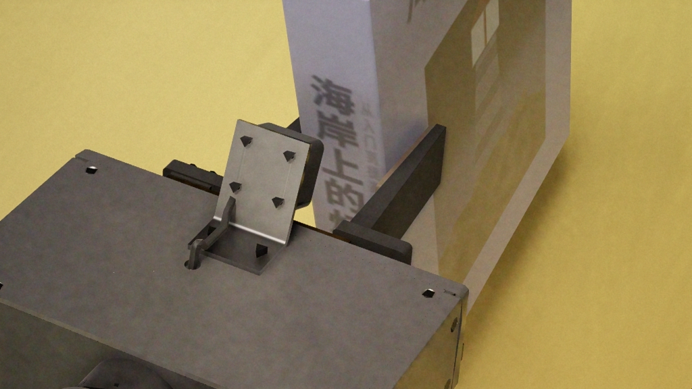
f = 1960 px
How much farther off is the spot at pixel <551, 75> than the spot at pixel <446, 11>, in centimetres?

15.2

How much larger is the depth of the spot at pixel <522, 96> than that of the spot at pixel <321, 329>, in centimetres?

21.3

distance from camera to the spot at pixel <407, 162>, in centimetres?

70.0

